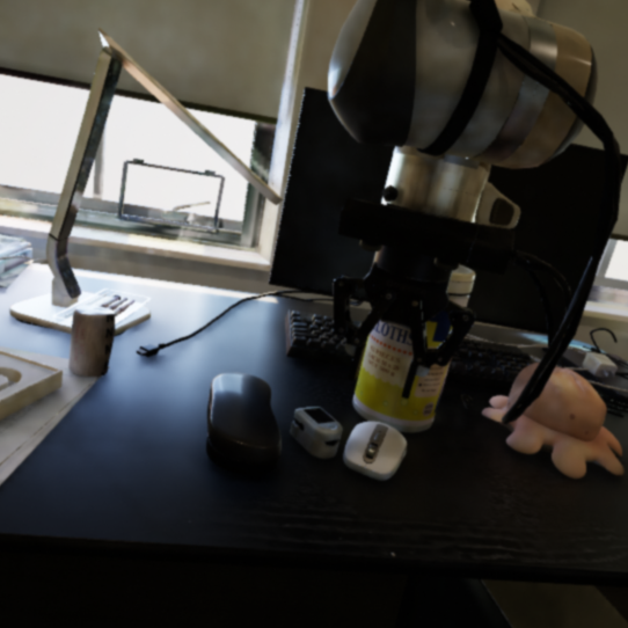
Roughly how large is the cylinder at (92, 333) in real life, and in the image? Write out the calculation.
Real size ≈ 8.7 cm
Edges: (87, 376), (96, 305)
Size in pixels = √((96 − 87)² + (376 − 305)²) = 72 px
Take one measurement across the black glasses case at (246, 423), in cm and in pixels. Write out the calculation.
Real size ≈ 7.0 cm
Edges: (207, 423), (276, 423)
Size in pixels = 276 − 207 = 69 px
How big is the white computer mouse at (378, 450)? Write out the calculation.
Real size ≈ 5.9 cm
Edges: (349, 436), (400, 462)
Size in pixels = √((400 − 349)² + (462 − 436)²) = 57 px
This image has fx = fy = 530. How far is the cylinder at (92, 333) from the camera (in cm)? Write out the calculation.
Depth = focal length × real size ÷ size in pixels = 530 × 8.7 ÷ 72 = 64.0 cm
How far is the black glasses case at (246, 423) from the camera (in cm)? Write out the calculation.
Depth = focal length × real size ÷ size in pixels = 530 × 7.0 ÷ 69 = 53.8 cm
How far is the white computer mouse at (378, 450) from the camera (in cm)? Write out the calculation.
Depth = focal length × real size ÷ size in pixels = 530 × 5.9 ÷ 57 = 54.9 cm
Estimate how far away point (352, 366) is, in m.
0.540
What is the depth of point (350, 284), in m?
0.518
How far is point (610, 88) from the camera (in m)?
1.277
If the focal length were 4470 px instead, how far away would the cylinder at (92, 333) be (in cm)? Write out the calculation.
Depth = focal length × real size ÷ size in pixels = 4470 × 8.7 ÷ 72 = 540.1 cm
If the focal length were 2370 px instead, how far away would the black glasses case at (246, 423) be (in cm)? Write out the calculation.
Depth = focal length × real size ÷ size in pixels = 2370 × 7.0 ÷ 69 = 240.4 cm
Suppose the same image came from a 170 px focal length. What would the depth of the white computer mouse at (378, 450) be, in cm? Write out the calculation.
Depth = focal length × real size ÷ size in pixels = 170 × 5.9 ÷ 57 = 17.6 cm
